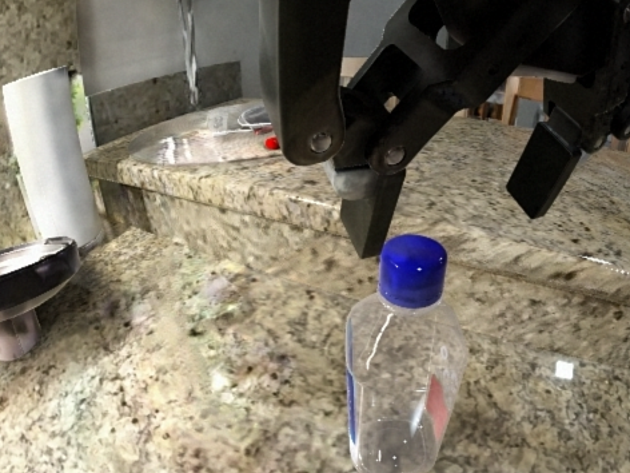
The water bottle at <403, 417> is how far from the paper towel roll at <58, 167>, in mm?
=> Approximately 546 millimetres.
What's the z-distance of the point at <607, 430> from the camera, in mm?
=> Roughly 221 millimetres from the viewpoint.
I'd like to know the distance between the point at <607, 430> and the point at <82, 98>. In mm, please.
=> ~908 millimetres
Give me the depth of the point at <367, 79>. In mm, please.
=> 92 millimetres.
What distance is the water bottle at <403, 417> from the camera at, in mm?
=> Depth: 179 millimetres.
